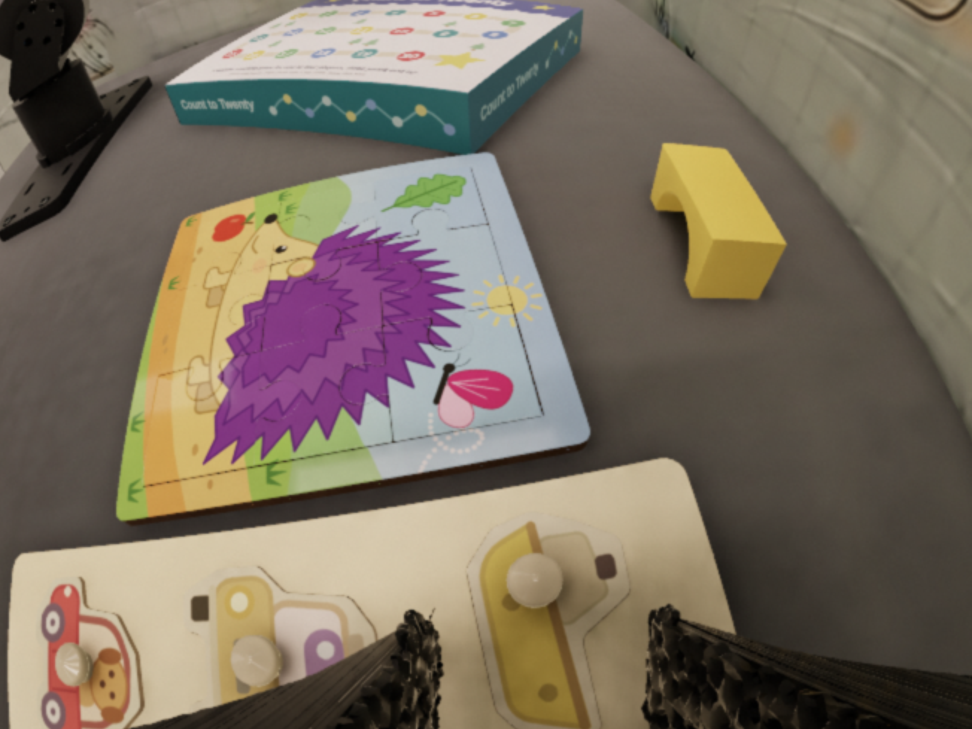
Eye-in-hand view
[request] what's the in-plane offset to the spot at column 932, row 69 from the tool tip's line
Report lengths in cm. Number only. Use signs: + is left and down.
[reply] -16.4, -16.9
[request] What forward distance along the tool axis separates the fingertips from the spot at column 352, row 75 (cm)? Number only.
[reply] 15.0
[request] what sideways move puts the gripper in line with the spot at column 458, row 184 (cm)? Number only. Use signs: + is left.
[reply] 2.3
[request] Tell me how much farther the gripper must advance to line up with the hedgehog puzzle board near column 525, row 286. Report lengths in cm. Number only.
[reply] 9.4
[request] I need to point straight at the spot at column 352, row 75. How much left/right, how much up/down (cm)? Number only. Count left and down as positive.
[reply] 7.5, -17.7
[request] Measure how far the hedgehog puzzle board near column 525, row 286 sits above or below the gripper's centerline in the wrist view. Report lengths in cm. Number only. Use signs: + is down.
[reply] -6.6
